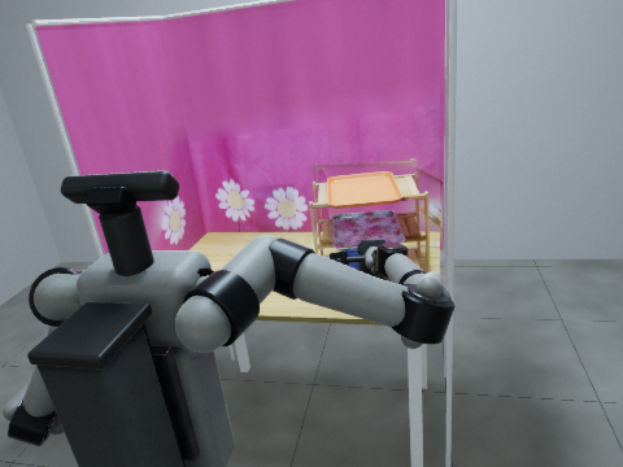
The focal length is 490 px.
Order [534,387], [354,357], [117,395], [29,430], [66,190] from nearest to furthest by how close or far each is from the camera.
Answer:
[117,395] < [66,190] < [29,430] < [534,387] < [354,357]

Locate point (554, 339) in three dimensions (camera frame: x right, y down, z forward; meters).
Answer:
(1.193, 0.521, 2.428)

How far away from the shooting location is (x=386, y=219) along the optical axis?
1693 mm

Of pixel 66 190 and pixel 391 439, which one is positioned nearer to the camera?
pixel 66 190

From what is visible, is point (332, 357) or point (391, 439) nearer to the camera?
point (391, 439)

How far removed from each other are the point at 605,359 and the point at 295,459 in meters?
1.479

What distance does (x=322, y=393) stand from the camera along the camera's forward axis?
222.7 centimetres

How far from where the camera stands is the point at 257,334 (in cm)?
272.1

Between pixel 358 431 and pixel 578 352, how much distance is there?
1.133 meters

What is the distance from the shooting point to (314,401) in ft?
7.168

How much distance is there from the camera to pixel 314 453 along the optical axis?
75.47 inches

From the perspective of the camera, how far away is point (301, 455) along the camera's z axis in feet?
6.269

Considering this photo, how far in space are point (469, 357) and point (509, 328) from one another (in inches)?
13.05

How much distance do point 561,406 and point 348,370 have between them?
91.0 cm

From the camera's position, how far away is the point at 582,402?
2.034m

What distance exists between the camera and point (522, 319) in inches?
102.42

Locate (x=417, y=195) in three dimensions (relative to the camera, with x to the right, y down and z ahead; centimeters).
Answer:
(32.0, -11.5, 149.3)
